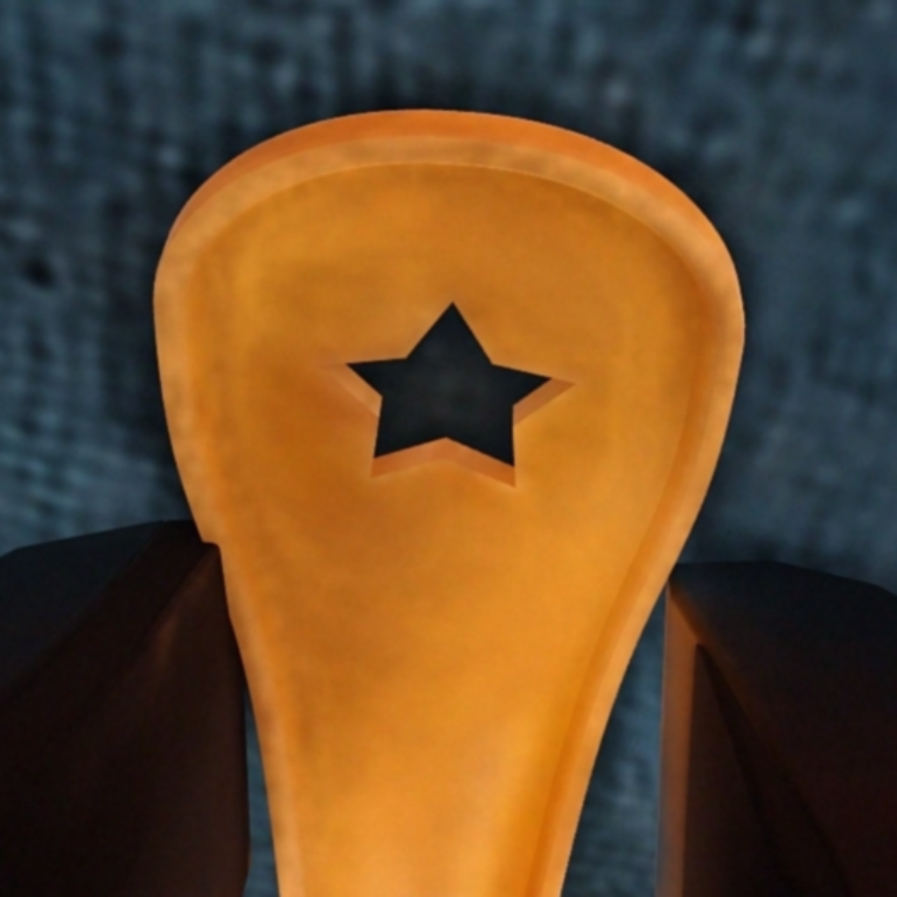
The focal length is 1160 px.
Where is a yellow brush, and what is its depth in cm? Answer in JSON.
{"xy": [443, 624], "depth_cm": 6.8}
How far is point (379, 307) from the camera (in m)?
0.053
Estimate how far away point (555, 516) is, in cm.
6.3
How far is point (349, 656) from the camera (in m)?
0.068
